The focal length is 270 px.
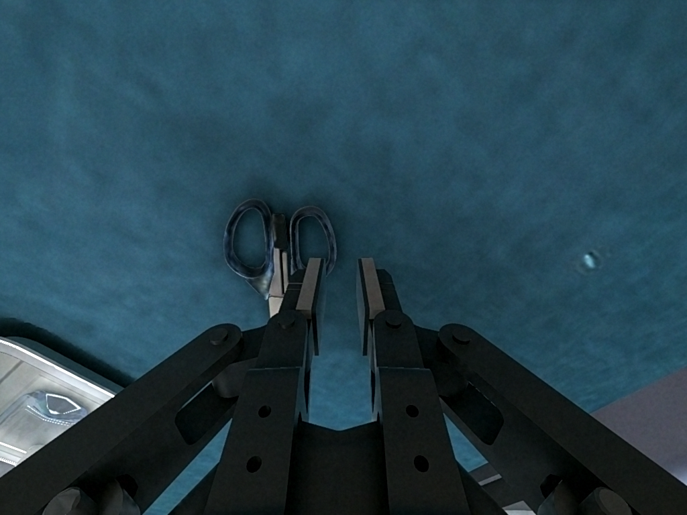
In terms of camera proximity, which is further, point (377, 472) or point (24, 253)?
point (24, 253)

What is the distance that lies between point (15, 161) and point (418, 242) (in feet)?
0.714

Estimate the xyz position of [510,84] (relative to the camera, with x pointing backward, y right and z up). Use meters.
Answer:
(-0.122, 0.075, 0.078)

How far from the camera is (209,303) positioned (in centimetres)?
18.5

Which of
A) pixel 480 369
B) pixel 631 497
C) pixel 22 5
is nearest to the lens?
pixel 631 497

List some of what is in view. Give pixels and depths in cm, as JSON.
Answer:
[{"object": "scissors", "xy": [264, 288], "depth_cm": 16.8}]

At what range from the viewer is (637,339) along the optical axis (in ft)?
0.662

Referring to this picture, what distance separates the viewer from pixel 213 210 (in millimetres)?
152

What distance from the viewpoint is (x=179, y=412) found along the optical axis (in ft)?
0.256

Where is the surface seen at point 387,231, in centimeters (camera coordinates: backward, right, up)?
(-15.8, 2.6, 1.5)

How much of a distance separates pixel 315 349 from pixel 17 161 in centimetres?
18.2

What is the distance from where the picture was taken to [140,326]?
19.6cm

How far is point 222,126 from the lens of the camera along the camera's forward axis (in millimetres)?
130

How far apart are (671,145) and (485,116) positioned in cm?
9.6

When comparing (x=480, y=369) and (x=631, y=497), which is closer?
(x=631, y=497)

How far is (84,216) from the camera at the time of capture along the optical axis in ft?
0.504

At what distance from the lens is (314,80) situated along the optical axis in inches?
4.77

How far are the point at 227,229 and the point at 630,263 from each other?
244mm
